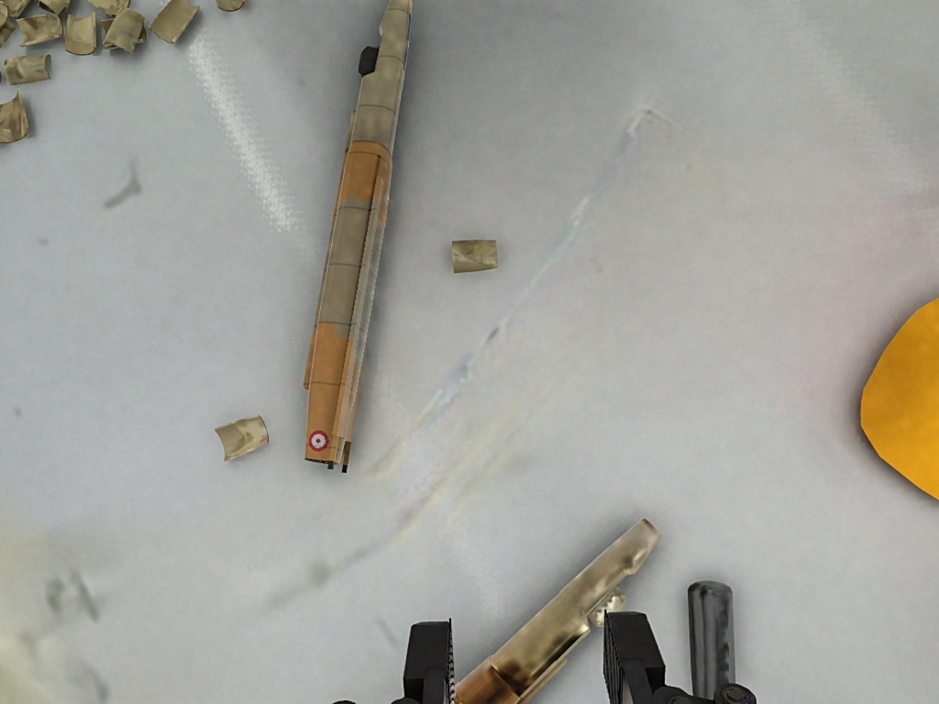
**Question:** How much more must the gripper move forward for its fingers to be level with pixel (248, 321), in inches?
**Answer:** 4.3 inches.

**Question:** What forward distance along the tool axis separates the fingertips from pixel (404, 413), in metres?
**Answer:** 0.090 metres.

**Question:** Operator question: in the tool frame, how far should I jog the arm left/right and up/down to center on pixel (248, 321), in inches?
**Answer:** 3.5 inches left and 1.6 inches up.

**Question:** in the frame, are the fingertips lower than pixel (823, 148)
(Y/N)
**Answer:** Y.

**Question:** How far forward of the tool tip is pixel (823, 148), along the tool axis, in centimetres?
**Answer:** 13.2 centimetres.

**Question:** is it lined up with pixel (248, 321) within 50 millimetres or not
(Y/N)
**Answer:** N.

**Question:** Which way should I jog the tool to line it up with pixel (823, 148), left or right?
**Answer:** Right.

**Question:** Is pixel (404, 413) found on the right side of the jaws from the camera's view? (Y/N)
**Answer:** N.

